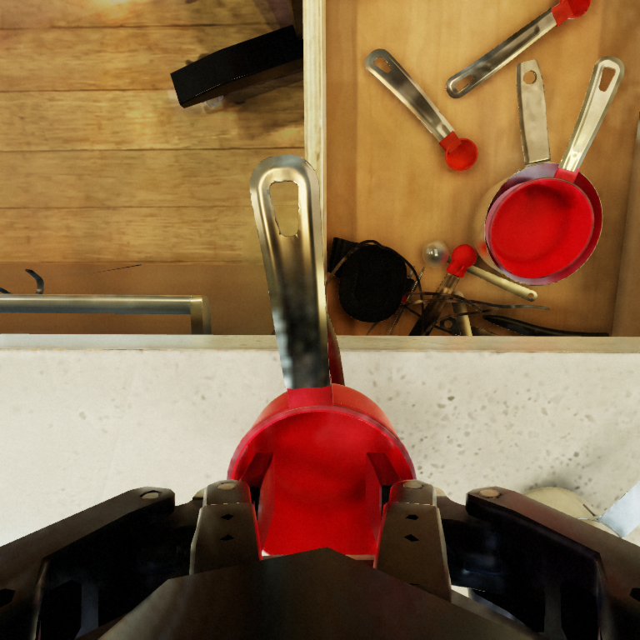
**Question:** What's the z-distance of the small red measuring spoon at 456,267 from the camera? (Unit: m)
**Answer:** 0.364m

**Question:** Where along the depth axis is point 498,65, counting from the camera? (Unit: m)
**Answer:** 0.332m

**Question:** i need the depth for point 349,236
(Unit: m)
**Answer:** 0.369m

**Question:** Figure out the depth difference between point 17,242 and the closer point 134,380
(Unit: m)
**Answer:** 0.910m

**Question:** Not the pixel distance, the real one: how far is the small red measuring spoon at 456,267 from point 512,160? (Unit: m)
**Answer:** 0.094m

